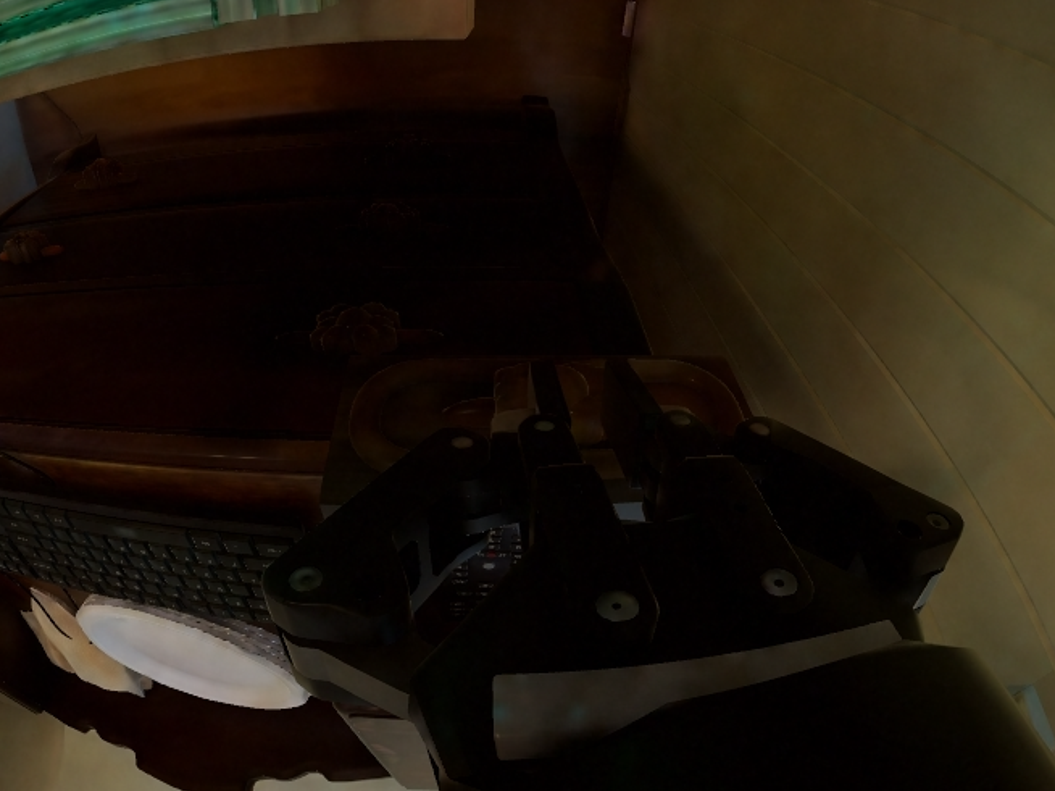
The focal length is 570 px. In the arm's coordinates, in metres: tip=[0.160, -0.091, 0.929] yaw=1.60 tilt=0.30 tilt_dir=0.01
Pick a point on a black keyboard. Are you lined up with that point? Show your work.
Black keyboard: pixel (25, 518)
Spot straight below the gripper: (487, 20)
Error right in the picture ≈ -0.391 m
Error up in the picture ≈ -0.200 m
Picture right, in the arm's axes = (cos(yaw), sin(yaw)) = (cos(1.60), sin(1.60)) = (-0.029, 1.000)
Picture up, in the arm's axes = (-sin(yaw), cos(yaw)) = (-1.000, -0.029)
Move = error right × picture right + error up × picture up = -0.391 × (-0.029, 1.000) + (-0.200) × (-1.000, -0.029) = (0.211, -0.385) m
Goal = tip + move = (0.160, -0.091) + (0.211, -0.385) = (0.371, -0.476) m
Distance to move = √(0.211² + (-0.385)²) = 0.439 m
Lined up (within 0.02 m)? 0.439 ≥ 0.02, so no
